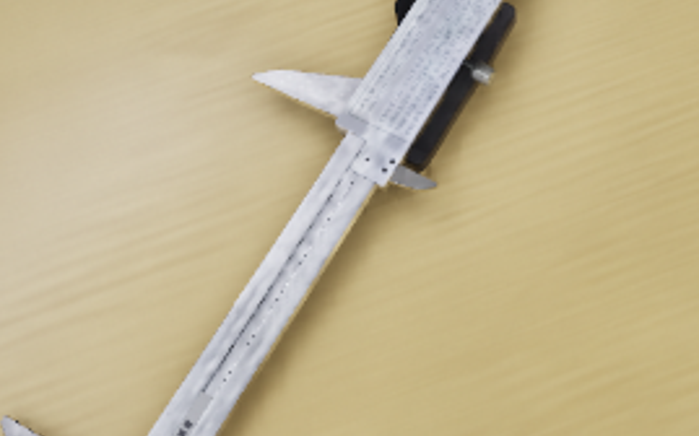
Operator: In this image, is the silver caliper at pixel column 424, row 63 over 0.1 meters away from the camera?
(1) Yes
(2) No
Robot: (1) Yes
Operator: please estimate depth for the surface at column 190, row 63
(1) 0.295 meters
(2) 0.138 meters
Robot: (1) 0.295 meters
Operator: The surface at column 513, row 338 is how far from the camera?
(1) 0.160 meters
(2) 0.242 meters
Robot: (2) 0.242 meters
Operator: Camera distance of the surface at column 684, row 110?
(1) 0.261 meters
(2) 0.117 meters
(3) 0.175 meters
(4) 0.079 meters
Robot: (1) 0.261 meters
